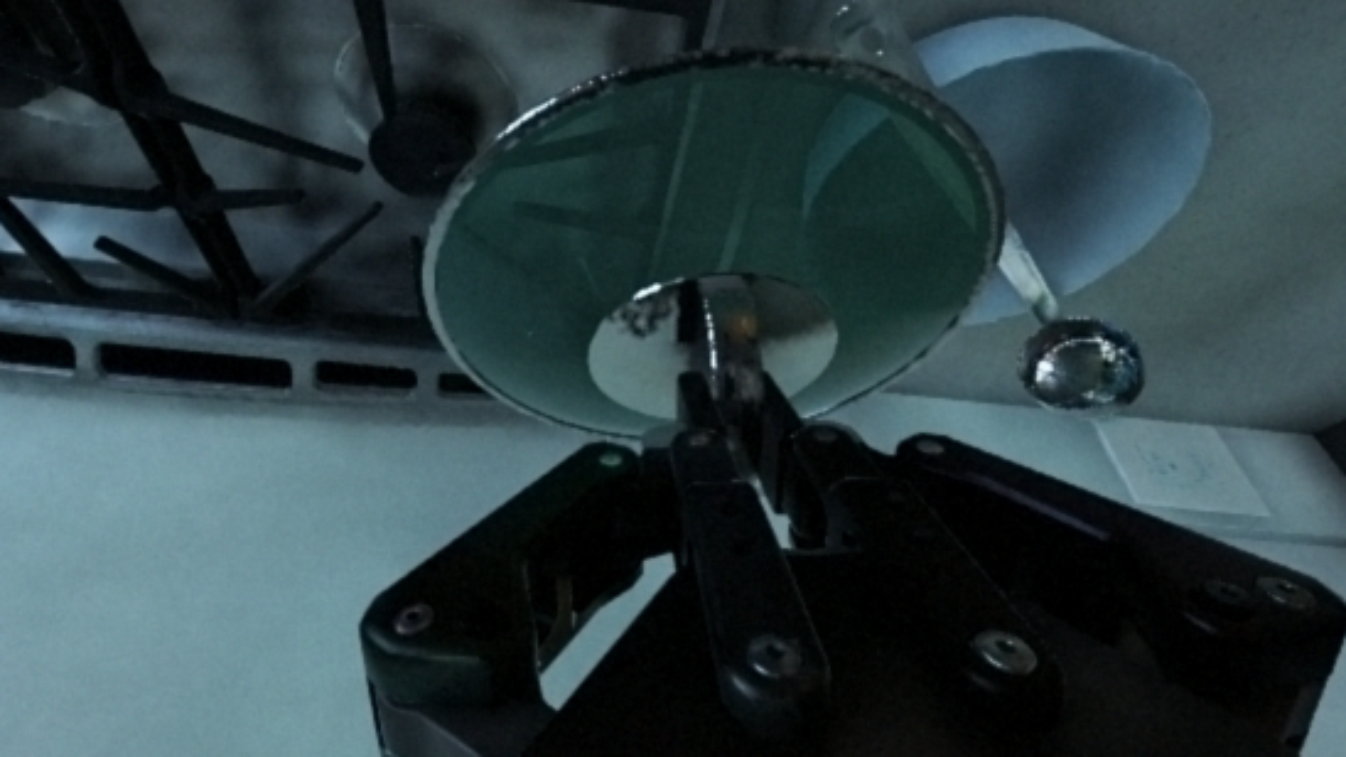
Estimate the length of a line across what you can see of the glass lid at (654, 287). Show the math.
Physical size ≈ 16.2 cm
Opposite edges: (502, 400), (925, 89)
Apparent size = √((925 - 502)² + (400 - 89)²) = 525 px
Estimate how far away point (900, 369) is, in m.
0.219
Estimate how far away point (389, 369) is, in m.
0.444
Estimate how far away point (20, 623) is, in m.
0.370
